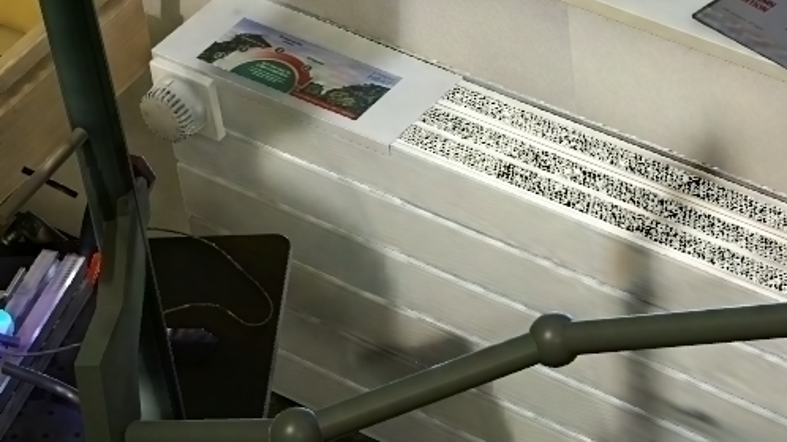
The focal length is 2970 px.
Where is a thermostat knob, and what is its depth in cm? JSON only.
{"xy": [176, 120], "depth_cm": 296.0}
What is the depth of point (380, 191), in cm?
291.0
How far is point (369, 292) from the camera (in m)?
3.02
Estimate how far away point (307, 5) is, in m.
3.02
